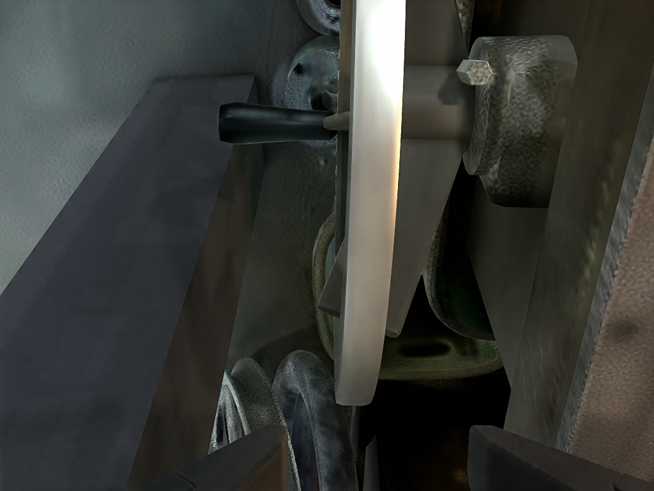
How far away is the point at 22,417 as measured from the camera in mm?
412

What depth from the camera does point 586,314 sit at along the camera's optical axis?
0.861 feet

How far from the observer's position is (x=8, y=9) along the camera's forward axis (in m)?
0.94

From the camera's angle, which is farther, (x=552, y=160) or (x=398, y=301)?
(x=552, y=160)

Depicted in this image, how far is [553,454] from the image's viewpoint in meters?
0.10

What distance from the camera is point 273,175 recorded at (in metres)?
1.05

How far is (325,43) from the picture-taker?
911mm

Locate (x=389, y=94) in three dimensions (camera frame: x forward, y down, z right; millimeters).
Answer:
(200, -42, 17)

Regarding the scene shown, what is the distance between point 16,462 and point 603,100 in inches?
13.37

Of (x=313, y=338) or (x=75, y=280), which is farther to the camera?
(x=313, y=338)

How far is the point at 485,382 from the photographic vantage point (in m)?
1.19

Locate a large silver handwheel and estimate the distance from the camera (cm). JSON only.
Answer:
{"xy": [389, 172], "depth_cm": 20.5}

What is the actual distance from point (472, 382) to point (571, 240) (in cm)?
95.1

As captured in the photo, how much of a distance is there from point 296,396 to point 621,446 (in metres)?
0.98

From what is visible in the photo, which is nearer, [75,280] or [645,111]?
[645,111]

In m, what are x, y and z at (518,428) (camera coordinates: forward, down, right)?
(0.348, 0.089, 0.094)

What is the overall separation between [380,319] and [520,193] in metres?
0.12

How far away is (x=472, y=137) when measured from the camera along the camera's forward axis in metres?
0.32
